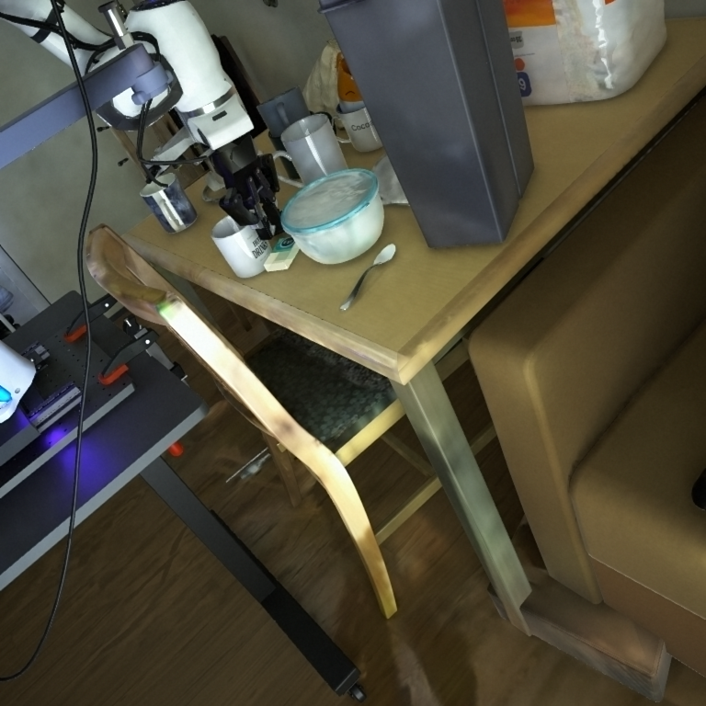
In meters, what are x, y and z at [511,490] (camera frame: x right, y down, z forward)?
(0.362, 0.314, 1.562)

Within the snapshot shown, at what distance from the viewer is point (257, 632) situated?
154.4 cm

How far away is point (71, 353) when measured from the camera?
44.21 inches

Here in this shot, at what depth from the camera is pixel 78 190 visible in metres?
2.679

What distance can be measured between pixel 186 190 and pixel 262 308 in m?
0.600

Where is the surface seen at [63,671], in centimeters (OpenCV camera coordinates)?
(-70.8, 78.0, 167.4)

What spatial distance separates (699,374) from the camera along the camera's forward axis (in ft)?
3.318

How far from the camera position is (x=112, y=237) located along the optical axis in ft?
4.160

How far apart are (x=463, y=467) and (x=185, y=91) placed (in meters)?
0.649

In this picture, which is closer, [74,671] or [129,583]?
[74,671]

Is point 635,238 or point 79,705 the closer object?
point 635,238

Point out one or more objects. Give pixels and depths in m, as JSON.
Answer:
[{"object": "blue patterned mug", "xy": [180, 210], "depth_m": 1.337}, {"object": "small packet", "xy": [281, 262], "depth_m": 1.079}, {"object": "gray bin", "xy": [438, 109], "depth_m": 0.802}, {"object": "tall mug", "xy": [313, 155], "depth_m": 1.155}, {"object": "chair", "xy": [322, 405], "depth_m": 1.289}]

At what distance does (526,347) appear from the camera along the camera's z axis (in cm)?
85.4

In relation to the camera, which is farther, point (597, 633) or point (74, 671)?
point (74, 671)

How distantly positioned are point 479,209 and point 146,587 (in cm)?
137.6

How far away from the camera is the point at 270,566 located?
166.6 centimetres

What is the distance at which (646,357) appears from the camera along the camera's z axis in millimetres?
1032

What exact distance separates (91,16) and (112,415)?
2.141 m
